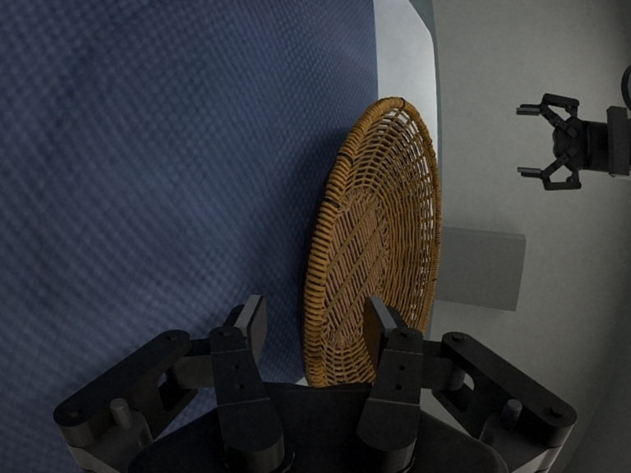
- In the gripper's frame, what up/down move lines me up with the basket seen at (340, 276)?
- Down 1.6 centimetres
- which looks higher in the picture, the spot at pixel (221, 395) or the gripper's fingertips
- The gripper's fingertips
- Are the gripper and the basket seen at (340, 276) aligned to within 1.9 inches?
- Yes
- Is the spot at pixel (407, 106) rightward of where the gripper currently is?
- Yes
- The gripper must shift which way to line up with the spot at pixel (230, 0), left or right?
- Left
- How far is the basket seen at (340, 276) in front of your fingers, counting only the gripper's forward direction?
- 11.3 centimetres
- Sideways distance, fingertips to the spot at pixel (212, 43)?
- Left 5.2 centimetres
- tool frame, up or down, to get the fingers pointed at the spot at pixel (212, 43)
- Up
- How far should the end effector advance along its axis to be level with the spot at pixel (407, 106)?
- 11.1 centimetres
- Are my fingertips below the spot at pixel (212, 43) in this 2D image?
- Yes
